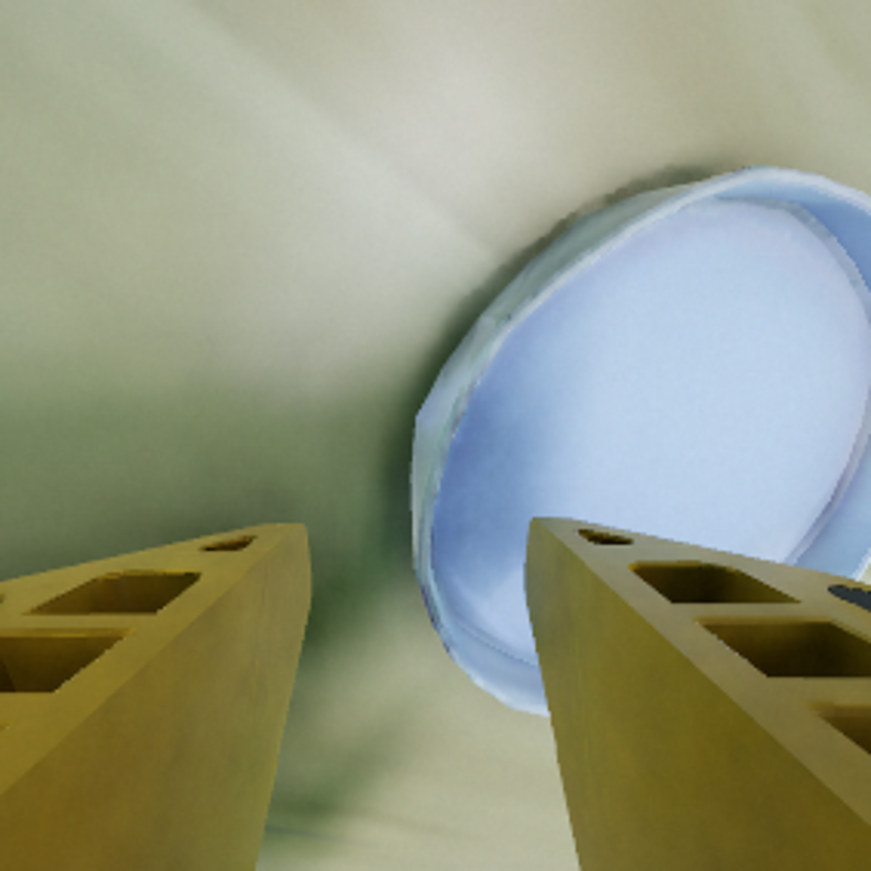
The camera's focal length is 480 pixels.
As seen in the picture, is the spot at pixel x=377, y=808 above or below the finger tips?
below

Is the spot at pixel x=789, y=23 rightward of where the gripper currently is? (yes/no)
yes

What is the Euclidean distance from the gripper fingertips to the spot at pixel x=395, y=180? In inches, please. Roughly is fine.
about 2 in

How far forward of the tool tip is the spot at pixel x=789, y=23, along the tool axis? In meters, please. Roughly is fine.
about 0.03 m

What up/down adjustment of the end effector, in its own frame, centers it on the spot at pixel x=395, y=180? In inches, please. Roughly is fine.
up by 2 in

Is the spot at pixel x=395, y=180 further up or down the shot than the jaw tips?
up

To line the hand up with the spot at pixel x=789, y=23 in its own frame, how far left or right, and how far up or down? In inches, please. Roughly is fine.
right by 2 in and up by 3 in

